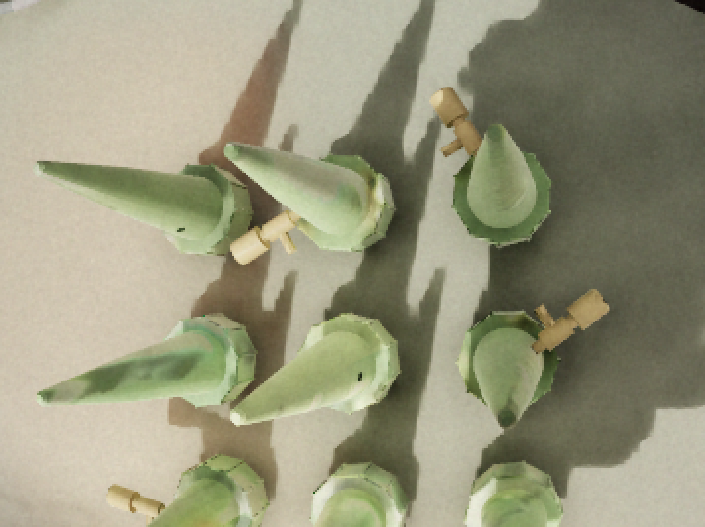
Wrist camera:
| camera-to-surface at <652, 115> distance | 190 mm |
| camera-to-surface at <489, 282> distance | 203 mm |
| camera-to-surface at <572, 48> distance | 198 mm |
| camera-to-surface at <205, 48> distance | 232 mm |
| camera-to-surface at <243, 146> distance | 123 mm |
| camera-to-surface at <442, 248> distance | 207 mm |
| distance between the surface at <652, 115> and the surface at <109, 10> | 226 mm |
